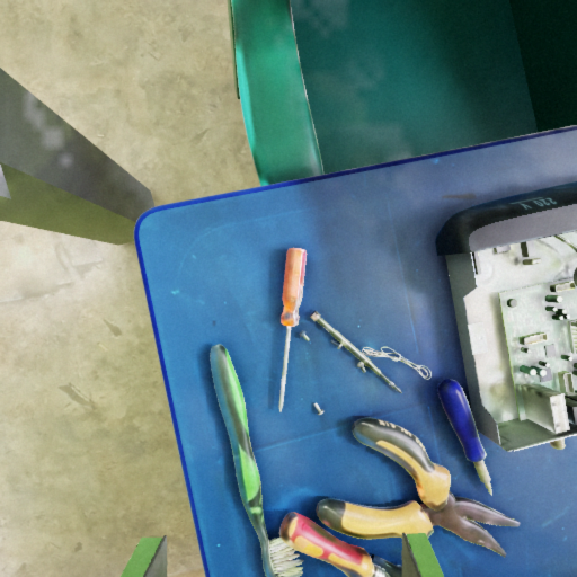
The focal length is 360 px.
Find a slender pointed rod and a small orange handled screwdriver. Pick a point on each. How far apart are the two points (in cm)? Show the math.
Slender pointed rod: pixel (365, 358), depth ≈ 28.3 cm
Small orange handled screwdriver: pixel (290, 293), depth ≈ 26.6 cm
Offset in the image plane ≈ 7.9 cm
Depth offset = 28.3 − 26.6 = 1.7 cm
Distance = √(offset in the image plane² + depth offset²) = √(7.9² + 1.7²) = 8.1 cm
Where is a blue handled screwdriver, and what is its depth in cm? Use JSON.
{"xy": [459, 423], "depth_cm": 28.2}
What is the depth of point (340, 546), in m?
0.28
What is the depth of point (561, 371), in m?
0.30
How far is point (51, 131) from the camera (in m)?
0.44
